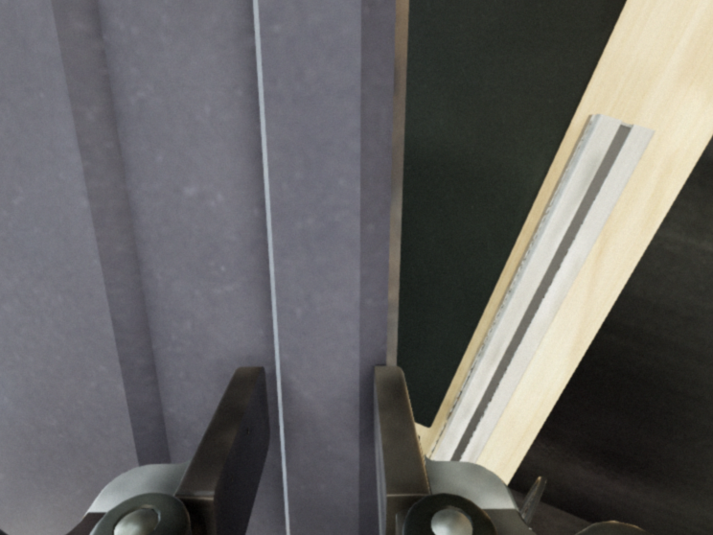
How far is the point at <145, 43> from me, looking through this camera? 9.3 centimeters, roughly.
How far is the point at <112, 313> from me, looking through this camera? 11.2 centimeters, roughly.
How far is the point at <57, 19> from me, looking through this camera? 9.1 centimeters, roughly.
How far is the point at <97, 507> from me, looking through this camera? 6.3 centimeters, roughly.
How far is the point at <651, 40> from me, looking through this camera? 31.2 centimeters, roughly.
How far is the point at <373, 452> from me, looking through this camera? 10.4 centimeters, roughly.
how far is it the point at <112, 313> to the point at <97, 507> Close to 6.0 centimeters.
